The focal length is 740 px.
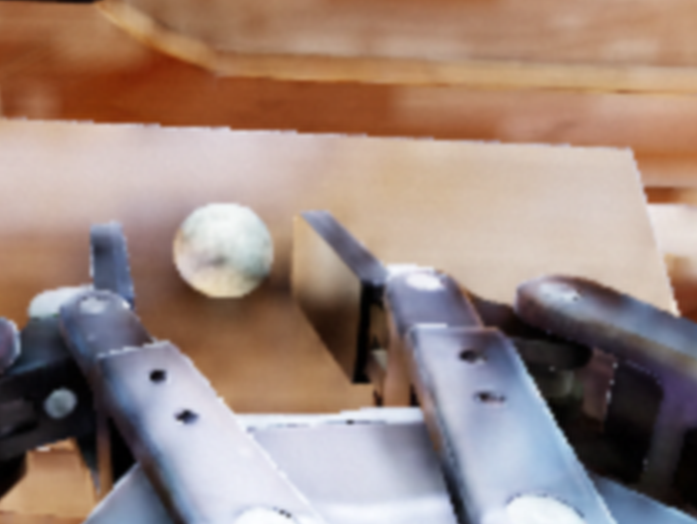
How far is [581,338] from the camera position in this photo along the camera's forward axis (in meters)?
0.127

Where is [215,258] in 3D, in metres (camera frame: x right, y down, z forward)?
(-0.028, -0.001, 0.154)

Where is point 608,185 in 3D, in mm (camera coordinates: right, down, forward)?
(55, -19, 211)

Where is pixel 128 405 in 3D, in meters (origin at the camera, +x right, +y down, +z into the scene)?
(-0.026, 0.017, 0.084)

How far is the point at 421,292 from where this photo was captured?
0.129 meters

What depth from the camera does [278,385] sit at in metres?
0.165

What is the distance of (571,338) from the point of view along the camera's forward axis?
128 millimetres

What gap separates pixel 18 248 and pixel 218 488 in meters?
0.110

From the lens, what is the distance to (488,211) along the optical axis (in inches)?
7.84

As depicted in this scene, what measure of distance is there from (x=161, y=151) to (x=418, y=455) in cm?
11.4

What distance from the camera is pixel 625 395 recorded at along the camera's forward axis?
0.437 feet

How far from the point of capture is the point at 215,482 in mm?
75

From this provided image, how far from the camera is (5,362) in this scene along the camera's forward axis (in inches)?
3.97

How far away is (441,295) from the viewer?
12.9cm
